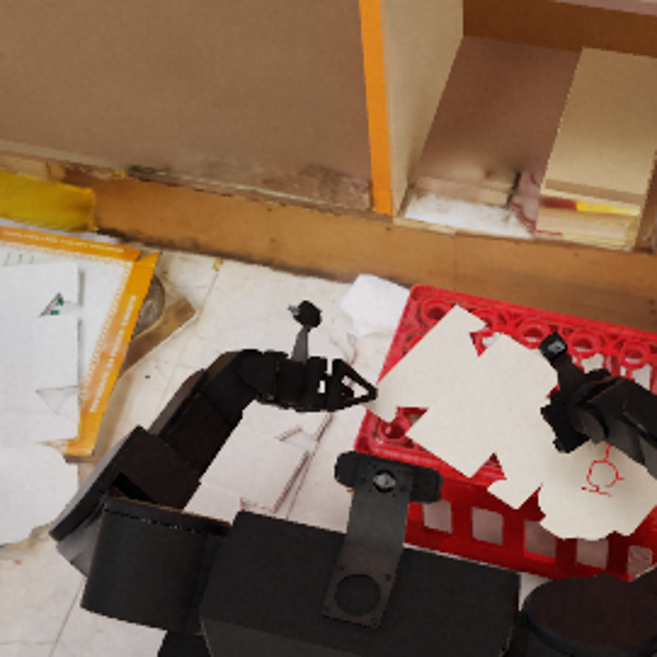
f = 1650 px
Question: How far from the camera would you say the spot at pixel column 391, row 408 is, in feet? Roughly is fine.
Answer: around 7 ft

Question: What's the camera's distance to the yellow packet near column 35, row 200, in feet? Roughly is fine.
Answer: around 9 ft

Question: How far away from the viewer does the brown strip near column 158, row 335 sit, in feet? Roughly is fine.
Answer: around 8 ft

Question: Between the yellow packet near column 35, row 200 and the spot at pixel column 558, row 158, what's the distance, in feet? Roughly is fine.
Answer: around 3 ft

